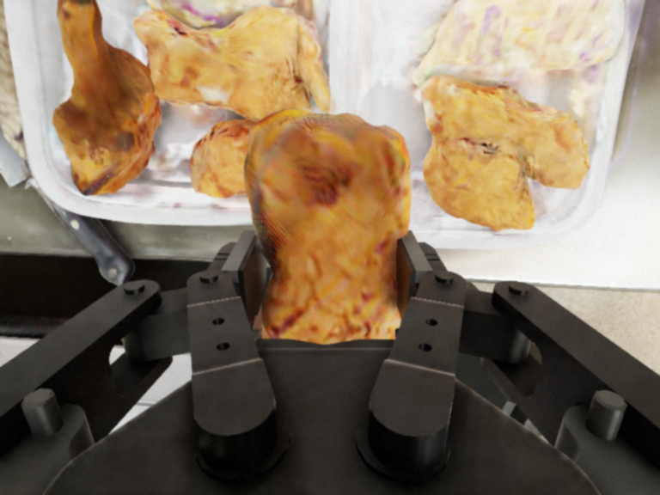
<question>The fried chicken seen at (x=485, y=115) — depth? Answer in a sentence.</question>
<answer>In this image, the depth of the fried chicken seen at (x=485, y=115) is roughly 263 mm.</answer>
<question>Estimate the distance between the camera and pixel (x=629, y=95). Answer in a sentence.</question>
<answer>Seen from the camera, pixel (x=629, y=95) lies at a depth of 313 mm.</answer>
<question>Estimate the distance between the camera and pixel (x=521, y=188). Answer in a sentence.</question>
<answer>Pixel (x=521, y=188) appears at a camera distance of 278 mm.</answer>
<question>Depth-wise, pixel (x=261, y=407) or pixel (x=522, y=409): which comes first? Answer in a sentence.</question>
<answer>Measured from the camera, the closer of pixel (x=261, y=407) and pixel (x=522, y=409) is pixel (x=261, y=407).</answer>
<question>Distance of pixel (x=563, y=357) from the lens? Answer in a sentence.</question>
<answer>Seen from the camera, pixel (x=563, y=357) lies at a depth of 87 mm.</answer>
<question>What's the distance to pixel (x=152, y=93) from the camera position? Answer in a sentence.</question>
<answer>By my estimate, pixel (x=152, y=93) is 259 mm from the camera.</answer>
